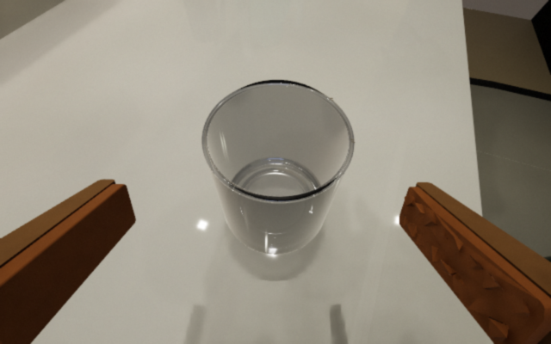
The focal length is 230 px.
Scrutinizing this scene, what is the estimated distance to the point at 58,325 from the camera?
0.144m

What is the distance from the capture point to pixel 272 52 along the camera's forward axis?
0.286 meters

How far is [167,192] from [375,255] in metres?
0.167

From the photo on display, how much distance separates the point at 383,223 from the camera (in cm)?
18.1

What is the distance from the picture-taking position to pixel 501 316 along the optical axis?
0.123 feet

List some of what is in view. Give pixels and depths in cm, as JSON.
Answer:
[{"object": "grey glass", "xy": [271, 205], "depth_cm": 9.4}]

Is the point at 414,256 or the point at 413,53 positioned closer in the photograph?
the point at 414,256

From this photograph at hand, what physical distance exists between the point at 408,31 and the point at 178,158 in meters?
0.337

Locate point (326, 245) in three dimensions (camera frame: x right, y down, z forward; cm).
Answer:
(3.7, 5.4, 17.1)

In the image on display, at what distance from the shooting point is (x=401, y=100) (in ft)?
0.818

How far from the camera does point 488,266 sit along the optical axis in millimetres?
40

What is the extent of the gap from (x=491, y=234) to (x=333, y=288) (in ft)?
0.430

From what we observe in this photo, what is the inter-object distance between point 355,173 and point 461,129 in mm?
124

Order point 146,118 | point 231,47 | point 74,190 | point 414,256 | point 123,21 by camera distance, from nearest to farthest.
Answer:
point 414,256
point 74,190
point 146,118
point 231,47
point 123,21

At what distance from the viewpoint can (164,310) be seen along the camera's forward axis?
0.149 meters

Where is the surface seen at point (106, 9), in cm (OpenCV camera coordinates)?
(-23.8, -23.0, 33.0)

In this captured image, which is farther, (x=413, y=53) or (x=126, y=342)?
(x=413, y=53)

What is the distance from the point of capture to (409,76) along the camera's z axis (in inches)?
10.61
